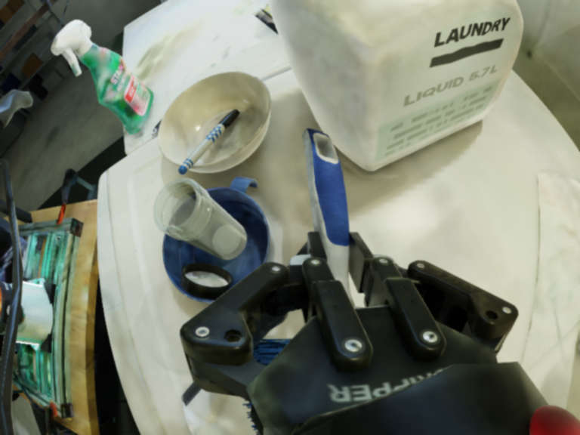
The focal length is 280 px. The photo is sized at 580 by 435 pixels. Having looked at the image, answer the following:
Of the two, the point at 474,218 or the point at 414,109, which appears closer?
the point at 414,109

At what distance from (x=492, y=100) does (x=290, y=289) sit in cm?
29.9

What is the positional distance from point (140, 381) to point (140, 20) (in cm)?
109.8

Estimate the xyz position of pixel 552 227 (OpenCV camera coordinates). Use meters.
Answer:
(0.304, 0.012, 0.218)

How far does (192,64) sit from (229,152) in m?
0.372

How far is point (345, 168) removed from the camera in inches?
11.51

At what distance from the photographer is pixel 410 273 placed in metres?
0.121

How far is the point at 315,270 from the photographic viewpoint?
11.8 cm

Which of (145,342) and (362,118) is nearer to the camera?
(362,118)

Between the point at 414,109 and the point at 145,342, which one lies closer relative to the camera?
the point at 414,109

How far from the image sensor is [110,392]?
1.226 metres

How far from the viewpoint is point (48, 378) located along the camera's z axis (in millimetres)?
430

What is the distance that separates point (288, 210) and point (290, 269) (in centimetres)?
16.2

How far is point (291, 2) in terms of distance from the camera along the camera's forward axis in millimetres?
139

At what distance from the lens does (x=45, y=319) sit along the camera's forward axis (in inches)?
17.01

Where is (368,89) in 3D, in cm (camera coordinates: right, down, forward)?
(4.9, -8.0, 15.6)

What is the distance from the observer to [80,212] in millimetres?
595
